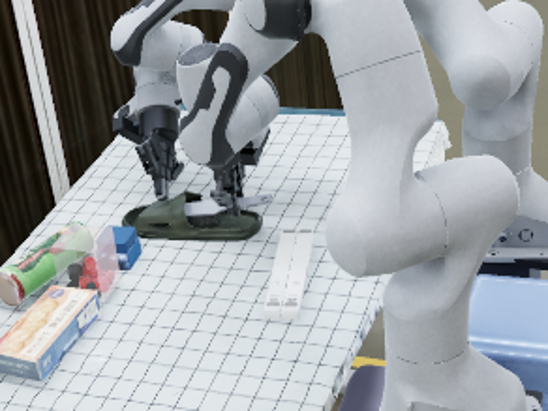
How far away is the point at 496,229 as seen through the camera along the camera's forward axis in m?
1.425

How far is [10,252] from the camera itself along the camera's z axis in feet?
8.820

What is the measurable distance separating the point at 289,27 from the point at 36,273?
76.2 cm

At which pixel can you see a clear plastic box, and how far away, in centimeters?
(76, 256), 189.4 centimeters

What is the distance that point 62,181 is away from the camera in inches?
104.64

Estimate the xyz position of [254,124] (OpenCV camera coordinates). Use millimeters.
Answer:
(-32, -127, 1800)

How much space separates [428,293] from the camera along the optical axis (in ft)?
4.748

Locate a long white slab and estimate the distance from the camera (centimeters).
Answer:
(280, 291), 188.3 centimeters

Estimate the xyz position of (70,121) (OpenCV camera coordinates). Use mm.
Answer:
(-471, -196, 2612)

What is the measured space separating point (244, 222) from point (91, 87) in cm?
68.8

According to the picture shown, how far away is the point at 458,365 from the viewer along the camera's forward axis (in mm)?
1494

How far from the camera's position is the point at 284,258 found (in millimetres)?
1975

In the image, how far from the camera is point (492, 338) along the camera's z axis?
1707 millimetres

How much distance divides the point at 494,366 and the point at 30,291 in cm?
83.2

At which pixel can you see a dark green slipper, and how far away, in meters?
(250,222), 2.101 meters

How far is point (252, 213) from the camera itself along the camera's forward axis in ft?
6.928

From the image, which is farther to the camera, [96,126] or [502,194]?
[96,126]

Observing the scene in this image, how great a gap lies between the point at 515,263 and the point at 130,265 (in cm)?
66.6
